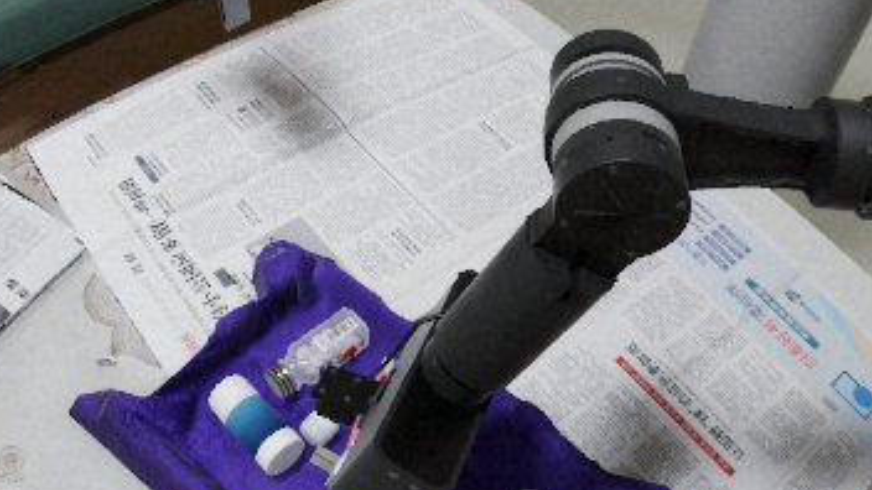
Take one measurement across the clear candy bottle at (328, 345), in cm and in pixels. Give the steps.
Real size ≈ 7.1 cm
Edges: (290, 373), (363, 321)
Size in the image = sqrt((363 - 290)^2 + (373 - 321)^2) = 90 px
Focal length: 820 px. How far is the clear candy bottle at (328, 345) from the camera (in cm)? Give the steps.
Depth = focal length * real size / size in the image = 820 * 7.1 / 90 = 64.7 cm
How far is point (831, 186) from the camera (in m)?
0.336
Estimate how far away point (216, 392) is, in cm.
59.0
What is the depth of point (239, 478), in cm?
59.0
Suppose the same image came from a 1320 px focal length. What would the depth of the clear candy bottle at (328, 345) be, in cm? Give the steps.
Depth = focal length * real size / size in the image = 1320 * 7.1 / 90 = 104.1 cm
